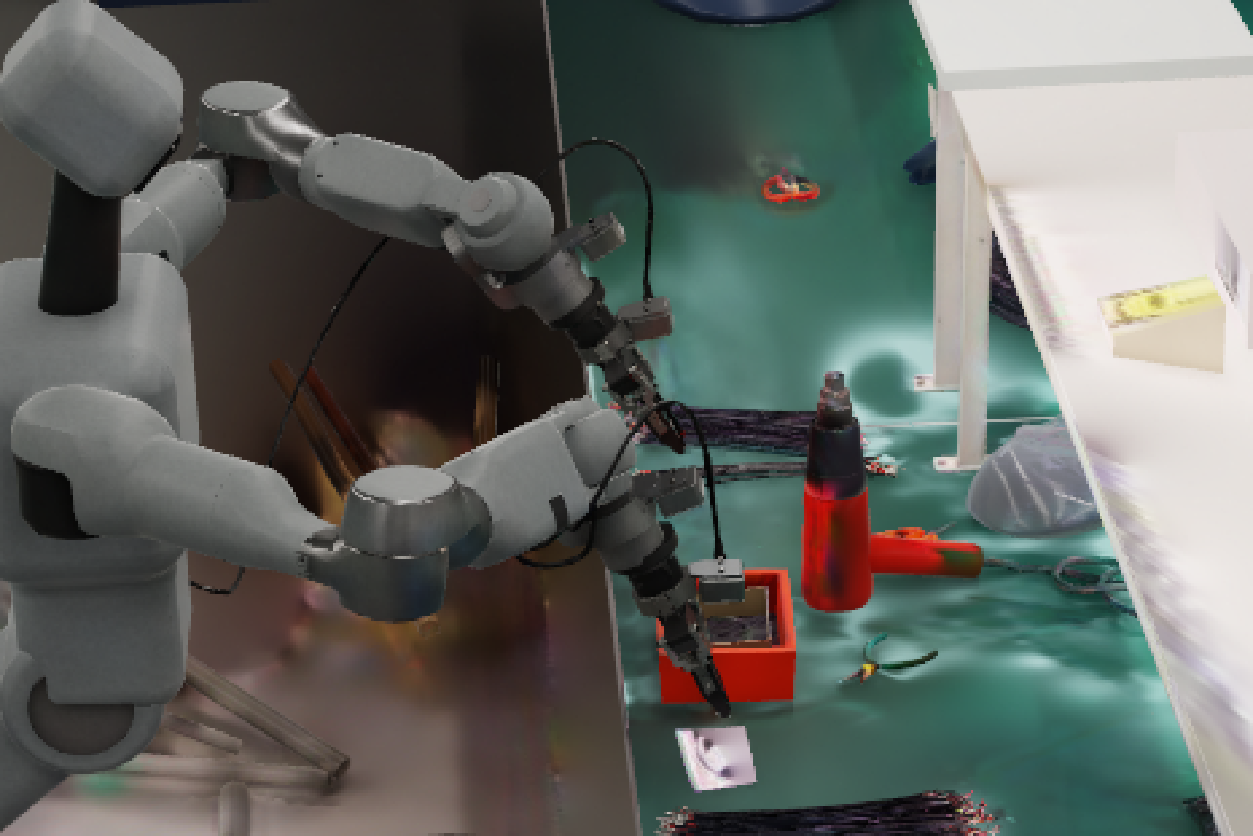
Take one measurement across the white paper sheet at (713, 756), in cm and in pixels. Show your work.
True size ~ 6.6 cm
Endpoints: (683, 762), (750, 750)
Apparent size = sqrt((750 - 683)**2 + (762 - 750)**2) = 68 px
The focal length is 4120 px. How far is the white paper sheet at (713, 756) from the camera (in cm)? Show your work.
Depth = focal length * true size / apparent size = 4120 * 6.6 / 68 = 399.9 cm
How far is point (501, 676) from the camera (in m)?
5.653
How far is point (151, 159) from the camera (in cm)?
365.5
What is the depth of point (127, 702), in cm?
384.4
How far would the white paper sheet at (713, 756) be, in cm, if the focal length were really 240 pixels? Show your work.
Depth = focal length * true size / apparent size = 240 * 6.6 / 68 = 23.3 cm
